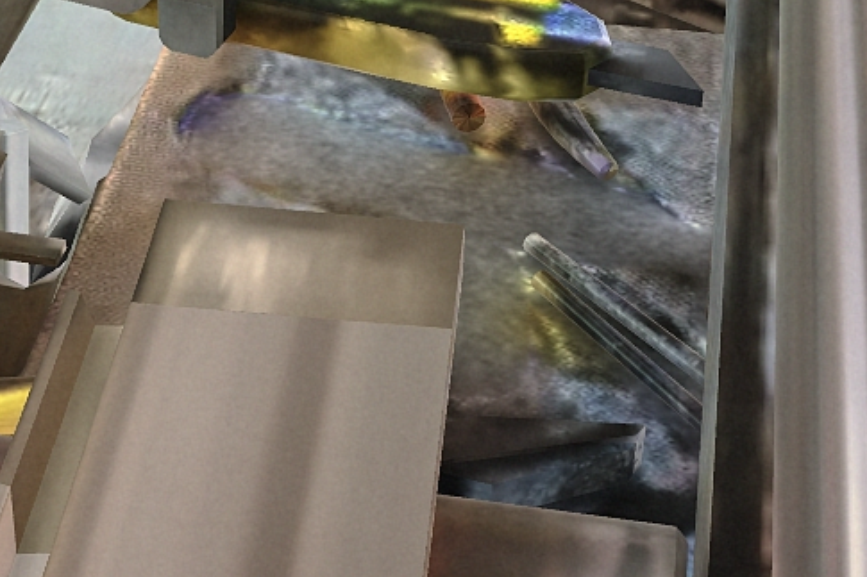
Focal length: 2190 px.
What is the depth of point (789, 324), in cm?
39.9
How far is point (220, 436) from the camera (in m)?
0.36
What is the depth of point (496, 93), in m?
0.60
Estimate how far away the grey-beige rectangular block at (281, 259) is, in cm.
41.1
